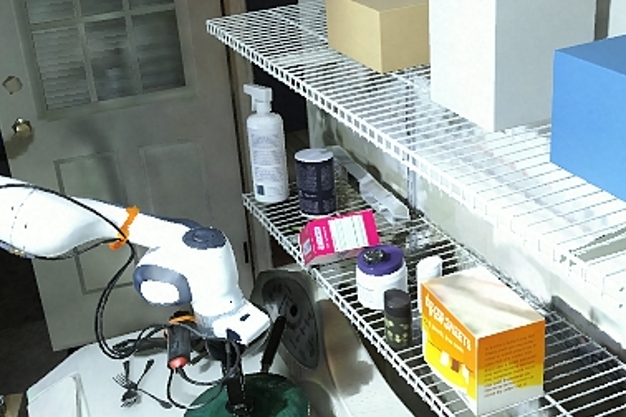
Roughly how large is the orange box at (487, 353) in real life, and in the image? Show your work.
Actual size ≈ 22.2 cm
Edges: (467, 269), (501, 408)
Size in pixels = √((501 − 467)² + (408 − 269)²) = 143 px
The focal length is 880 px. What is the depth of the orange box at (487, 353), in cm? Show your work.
Distance from the camera = focal length × actual size / size in pixels = 880 × 22.2 / 143 = 136.6 cm
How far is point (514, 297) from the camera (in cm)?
132.2
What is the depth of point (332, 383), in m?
1.763
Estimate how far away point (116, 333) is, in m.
3.373
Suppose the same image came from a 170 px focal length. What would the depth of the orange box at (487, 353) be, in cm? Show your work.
Distance from the camera = focal length × actual size / size in pixels = 170 × 22.2 / 143 = 26.4 cm
